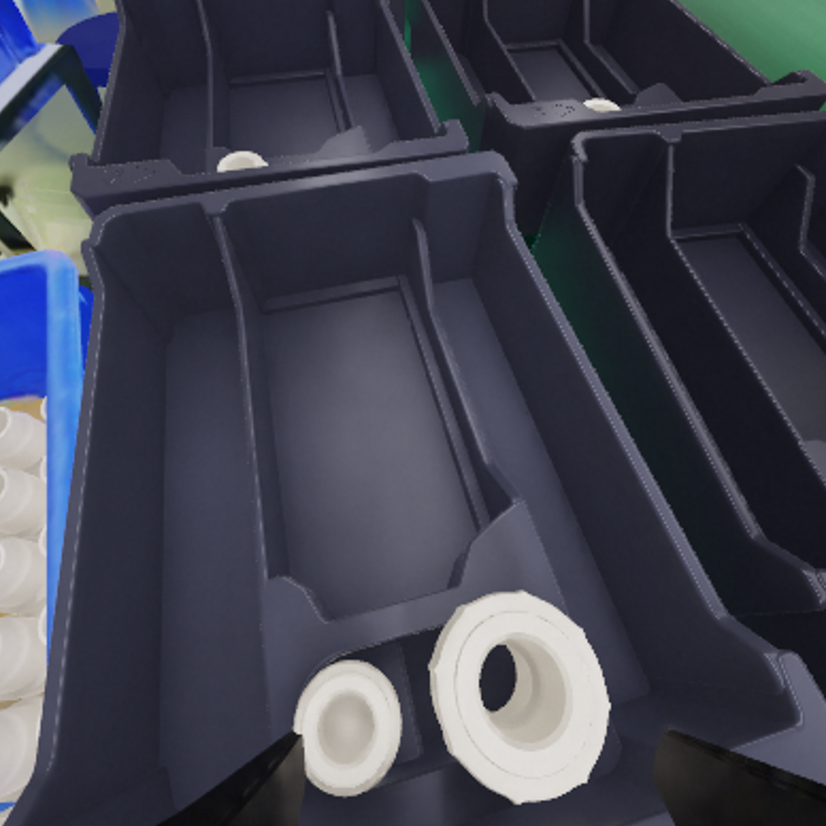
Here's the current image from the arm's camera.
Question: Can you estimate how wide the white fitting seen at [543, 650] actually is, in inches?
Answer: Just about 1.7 inches.

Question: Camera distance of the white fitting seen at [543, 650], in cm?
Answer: About 12.1 centimeters from the camera.

